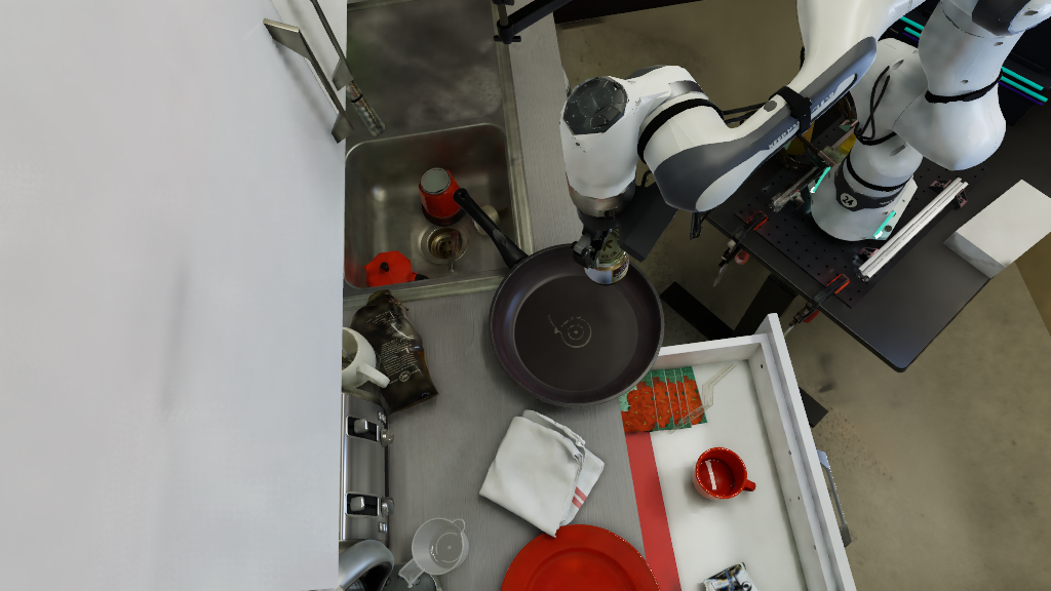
the white tea towel at [555, 464] distance from lens ... 1030 millimetres.
camera proximity the red container at [436, 201] vs the dark coffee bag at [409, 352] ... The dark coffee bag.
width of the white tea towel at [555, 464] ... 170 millimetres.
